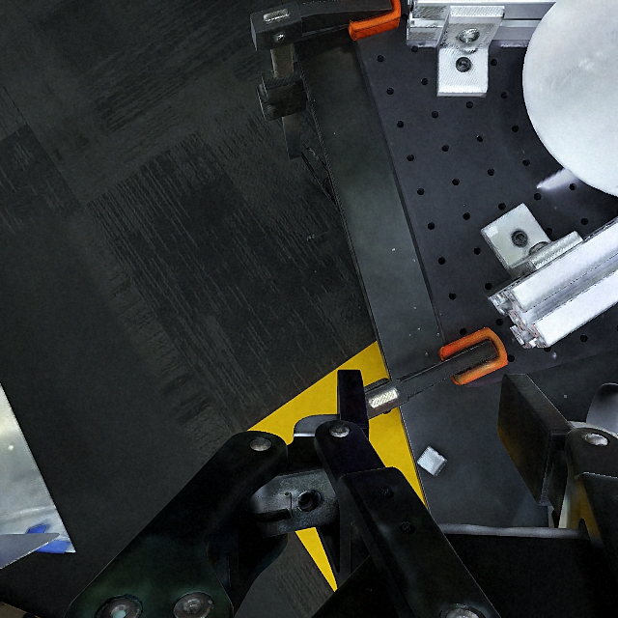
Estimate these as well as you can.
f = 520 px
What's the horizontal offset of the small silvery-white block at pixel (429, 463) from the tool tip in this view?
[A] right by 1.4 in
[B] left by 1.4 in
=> [A] right by 1.4 in
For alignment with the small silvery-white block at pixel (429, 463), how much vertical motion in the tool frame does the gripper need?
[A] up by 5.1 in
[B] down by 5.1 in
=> [B] down by 5.1 in
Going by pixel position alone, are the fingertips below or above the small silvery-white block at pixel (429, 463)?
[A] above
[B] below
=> [A] above
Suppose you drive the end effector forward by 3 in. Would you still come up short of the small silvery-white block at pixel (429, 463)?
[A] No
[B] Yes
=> [B] Yes
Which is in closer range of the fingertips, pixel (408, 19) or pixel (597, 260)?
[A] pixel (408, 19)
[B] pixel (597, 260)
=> [B] pixel (597, 260)
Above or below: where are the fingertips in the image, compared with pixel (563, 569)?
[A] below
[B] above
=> [B] above
